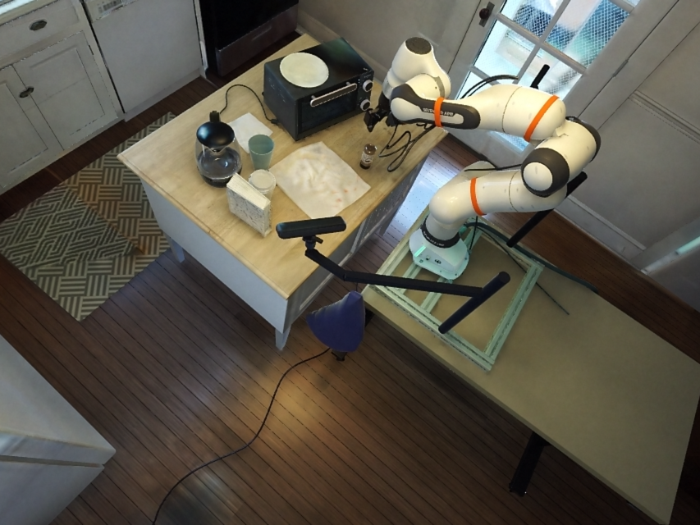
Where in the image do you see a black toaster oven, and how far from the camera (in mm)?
[281, 94], 1585 mm

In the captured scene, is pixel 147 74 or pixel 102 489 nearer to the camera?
pixel 102 489

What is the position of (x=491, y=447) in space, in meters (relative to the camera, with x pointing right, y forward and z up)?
(0.710, 2.212, -0.929)

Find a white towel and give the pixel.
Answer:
[308, 178]

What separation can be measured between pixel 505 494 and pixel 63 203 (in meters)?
2.721

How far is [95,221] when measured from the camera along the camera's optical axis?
2368 millimetres

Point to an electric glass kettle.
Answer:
(214, 147)

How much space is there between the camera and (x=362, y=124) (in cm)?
181.1

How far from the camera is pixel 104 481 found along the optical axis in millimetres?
1873

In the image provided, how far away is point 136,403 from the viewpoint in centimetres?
202.6

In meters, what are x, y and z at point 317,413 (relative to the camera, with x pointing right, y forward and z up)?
(-0.157, 2.142, -0.732)

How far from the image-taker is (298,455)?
2045 millimetres

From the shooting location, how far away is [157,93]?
9.006 ft

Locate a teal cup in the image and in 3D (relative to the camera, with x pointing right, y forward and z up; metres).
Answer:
(259, 143), at (-0.319, 1.568, 0.422)

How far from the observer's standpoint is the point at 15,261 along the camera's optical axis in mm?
2202

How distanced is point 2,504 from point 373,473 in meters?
1.400

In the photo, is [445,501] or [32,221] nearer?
[445,501]

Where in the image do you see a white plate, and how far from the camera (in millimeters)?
[302, 70], 1588 millimeters

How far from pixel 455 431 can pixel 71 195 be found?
239.3cm

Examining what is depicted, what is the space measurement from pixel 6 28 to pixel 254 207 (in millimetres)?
1423

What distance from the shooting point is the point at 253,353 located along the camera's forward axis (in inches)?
87.14

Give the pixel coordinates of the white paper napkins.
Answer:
(259, 199)

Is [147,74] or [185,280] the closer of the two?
[185,280]
